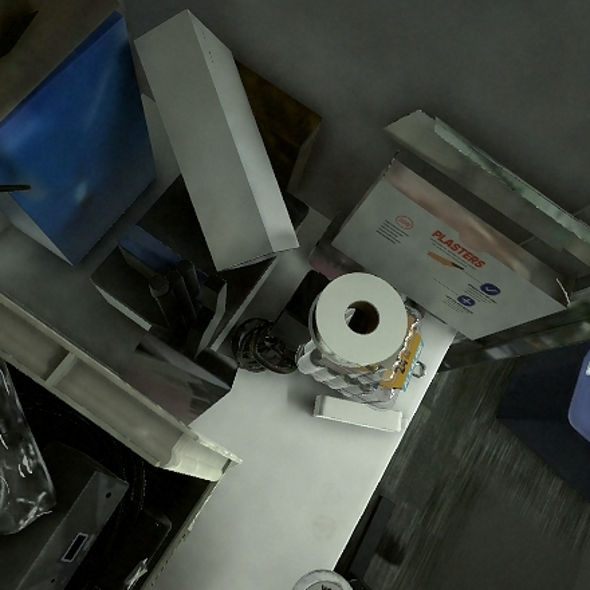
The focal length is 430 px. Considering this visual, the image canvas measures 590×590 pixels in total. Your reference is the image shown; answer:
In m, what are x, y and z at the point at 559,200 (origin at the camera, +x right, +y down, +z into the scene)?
(0.157, -0.056, 0.265)

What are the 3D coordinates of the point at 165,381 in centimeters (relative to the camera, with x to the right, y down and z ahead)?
(-8.5, 5.7, 28.2)

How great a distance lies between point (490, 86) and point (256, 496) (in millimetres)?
321

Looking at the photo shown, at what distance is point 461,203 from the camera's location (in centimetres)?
31.0

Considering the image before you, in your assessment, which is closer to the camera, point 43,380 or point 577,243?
point 43,380

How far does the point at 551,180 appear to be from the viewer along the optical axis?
25.6cm

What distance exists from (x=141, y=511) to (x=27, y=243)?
251 mm

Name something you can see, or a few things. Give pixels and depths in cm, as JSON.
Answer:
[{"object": "white printed box", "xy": [406, 232], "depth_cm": 30.3}, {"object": "white spool", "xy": [378, 343], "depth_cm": 27.2}]

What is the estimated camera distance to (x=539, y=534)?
5.800ft

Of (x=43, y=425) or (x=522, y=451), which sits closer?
(x=43, y=425)

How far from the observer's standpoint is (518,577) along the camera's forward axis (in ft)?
5.59

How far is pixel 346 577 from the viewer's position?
4.932 ft

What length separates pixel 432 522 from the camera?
170.0 centimetres

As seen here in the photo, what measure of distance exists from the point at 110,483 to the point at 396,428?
0.22 metres

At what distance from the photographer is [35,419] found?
271mm

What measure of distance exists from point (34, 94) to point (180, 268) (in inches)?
4.53

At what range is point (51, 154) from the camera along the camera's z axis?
0.26 metres

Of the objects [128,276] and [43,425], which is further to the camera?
[128,276]
